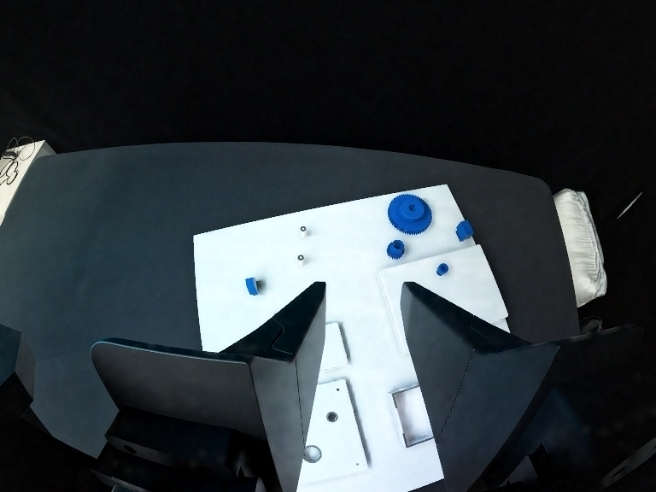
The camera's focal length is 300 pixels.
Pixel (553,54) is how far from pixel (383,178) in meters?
0.649 m

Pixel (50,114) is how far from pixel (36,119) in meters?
0.126 m

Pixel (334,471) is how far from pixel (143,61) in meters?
1.061 m

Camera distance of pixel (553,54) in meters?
0.520 m

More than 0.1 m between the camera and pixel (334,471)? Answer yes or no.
yes

